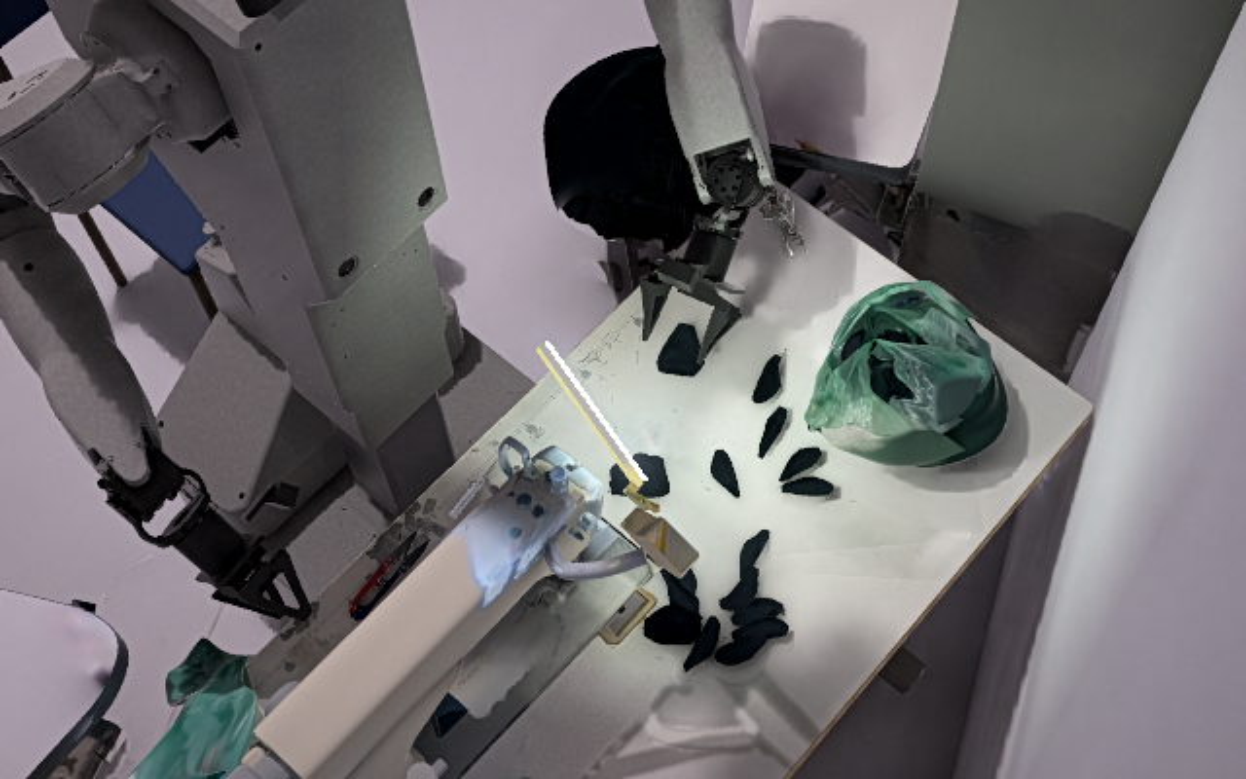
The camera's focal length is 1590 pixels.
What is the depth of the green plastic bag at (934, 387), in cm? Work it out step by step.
Physical size ≈ 22.5 cm
Edges: (831, 341), (1006, 420)
Size in pixels = √((1006 - 831)² + (420 - 341)²) = 192 px
Distance from the camera = focal length × physical size / size in pixels = 1590 × 22.5 / 192 = 186.3 cm
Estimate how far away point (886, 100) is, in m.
2.171
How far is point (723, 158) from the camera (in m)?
1.894
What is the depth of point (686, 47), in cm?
187.9
